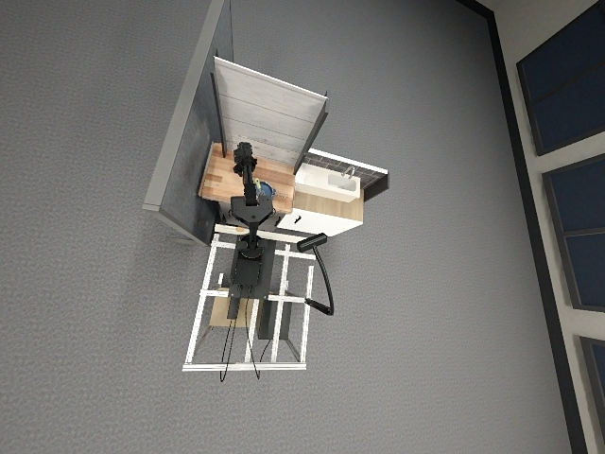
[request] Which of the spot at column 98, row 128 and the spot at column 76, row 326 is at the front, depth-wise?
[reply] The spot at column 76, row 326.
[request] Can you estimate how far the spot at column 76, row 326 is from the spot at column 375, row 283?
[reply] Roughly 6.5 ft.
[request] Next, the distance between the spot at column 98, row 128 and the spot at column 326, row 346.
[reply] Roughly 7.2 ft.
